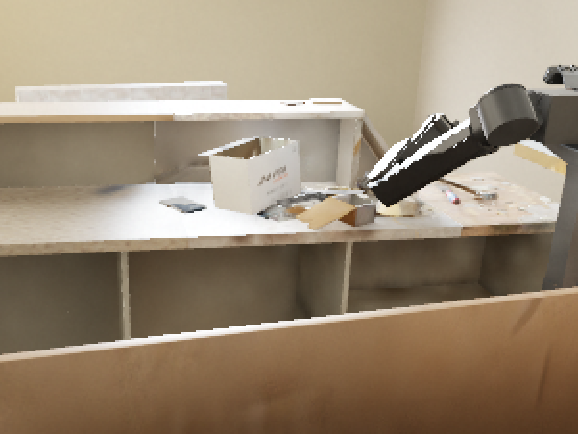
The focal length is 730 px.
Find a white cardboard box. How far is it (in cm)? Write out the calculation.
Location: (275, 168)
Edges: (211, 187), (299, 163)
Span in pixels = √((299 − 211)² + (187 − 163)²) = 91 px
Physical span ≈ 30.4 cm
Distance from the camera = focal length × physical span ÷ span in pixels = 730 × 30.4 ÷ 91 = 243.9 cm
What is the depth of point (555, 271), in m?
1.833
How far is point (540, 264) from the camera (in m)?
2.598
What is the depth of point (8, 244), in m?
2.065
